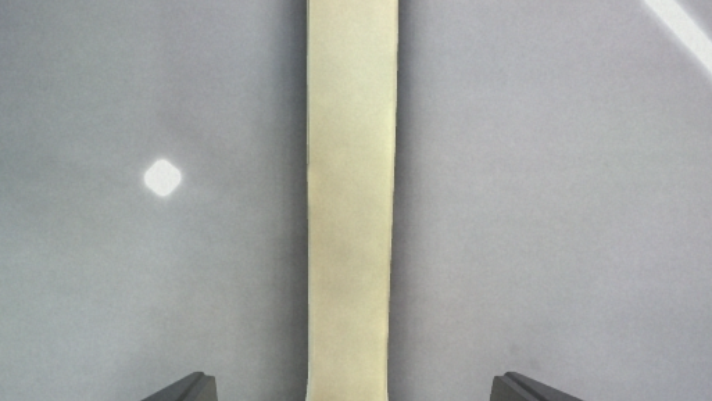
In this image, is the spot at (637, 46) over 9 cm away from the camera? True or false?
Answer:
True.
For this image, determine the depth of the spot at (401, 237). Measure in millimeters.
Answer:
138 mm.
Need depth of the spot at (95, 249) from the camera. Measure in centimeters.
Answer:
13.6 cm.
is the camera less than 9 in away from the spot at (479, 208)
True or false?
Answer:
True.
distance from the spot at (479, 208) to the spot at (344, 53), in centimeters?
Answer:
3.4 cm.
